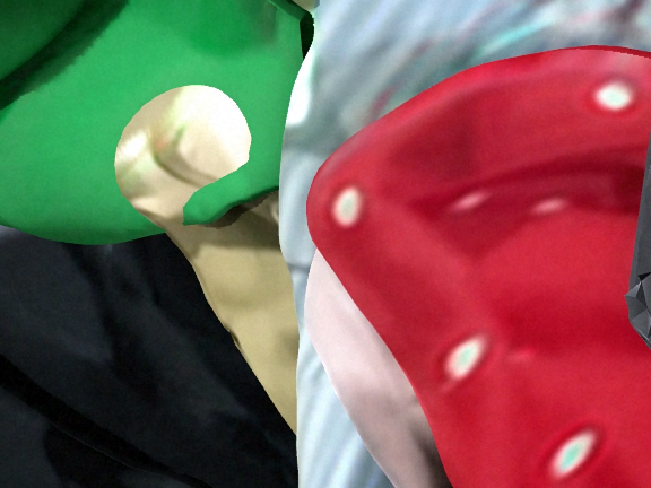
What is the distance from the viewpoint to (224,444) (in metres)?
0.278

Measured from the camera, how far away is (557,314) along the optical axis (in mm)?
136

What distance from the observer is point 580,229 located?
0.136 m

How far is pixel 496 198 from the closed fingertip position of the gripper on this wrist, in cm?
4.6

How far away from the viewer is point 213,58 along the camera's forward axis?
0.162 metres

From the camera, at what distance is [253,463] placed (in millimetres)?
277

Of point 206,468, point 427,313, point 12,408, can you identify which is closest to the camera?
point 427,313

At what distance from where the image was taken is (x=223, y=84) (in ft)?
0.526

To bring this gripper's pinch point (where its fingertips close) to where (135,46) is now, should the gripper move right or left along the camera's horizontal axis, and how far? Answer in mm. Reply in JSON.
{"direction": "left", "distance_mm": 33}

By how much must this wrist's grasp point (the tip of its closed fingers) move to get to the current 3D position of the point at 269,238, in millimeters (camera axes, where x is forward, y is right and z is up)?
(72, -9, -1)

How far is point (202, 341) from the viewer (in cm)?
27.6

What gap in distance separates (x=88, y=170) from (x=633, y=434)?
0.360ft

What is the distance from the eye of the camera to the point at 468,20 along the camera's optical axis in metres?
0.140

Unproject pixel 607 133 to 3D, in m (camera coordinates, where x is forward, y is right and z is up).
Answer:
(0.131, 0.040, 0.016)

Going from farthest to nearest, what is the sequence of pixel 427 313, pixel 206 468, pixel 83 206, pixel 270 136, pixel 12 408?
pixel 206 468
pixel 12 408
pixel 83 206
pixel 270 136
pixel 427 313

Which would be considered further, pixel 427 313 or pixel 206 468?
pixel 206 468

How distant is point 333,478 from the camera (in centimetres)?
15.1

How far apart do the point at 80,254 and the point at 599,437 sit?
18.9 centimetres

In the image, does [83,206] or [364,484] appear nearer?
[364,484]

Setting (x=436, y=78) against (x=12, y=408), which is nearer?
(x=436, y=78)

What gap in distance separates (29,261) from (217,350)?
0.223 ft

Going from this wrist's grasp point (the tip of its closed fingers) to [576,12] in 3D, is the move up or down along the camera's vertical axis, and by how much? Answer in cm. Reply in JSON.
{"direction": "up", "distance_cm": 3.4}

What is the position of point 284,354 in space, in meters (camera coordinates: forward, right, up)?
(0.165, -0.007, -0.020)

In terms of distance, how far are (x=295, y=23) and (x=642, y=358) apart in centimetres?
7.7

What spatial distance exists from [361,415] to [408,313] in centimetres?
2.2

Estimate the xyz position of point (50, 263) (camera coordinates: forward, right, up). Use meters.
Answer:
(0.288, -0.086, -0.006)
